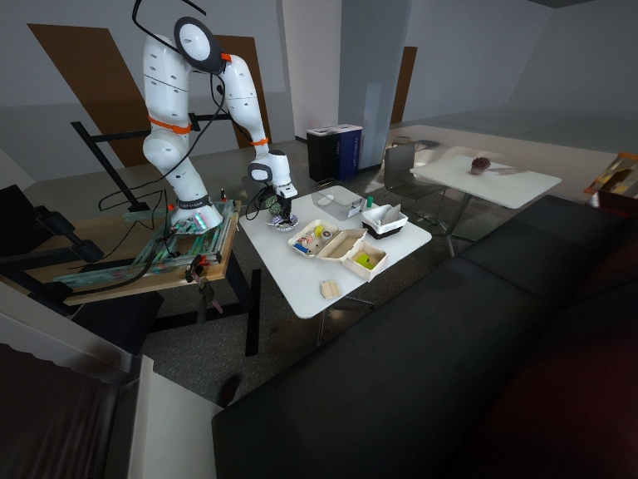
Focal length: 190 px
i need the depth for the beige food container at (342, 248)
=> It's roughly 31.5 inches from the lens.
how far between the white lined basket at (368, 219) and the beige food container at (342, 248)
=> I'd say 8.4 inches.
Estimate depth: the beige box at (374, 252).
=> Estimated at 31.5 inches.
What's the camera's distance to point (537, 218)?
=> Roughly 56.8 inches.
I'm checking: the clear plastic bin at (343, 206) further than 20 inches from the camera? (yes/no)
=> Yes
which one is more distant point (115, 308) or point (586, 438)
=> Looks like point (115, 308).
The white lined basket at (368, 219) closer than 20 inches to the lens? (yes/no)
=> No
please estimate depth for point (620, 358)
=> 17.6 inches, roughly.
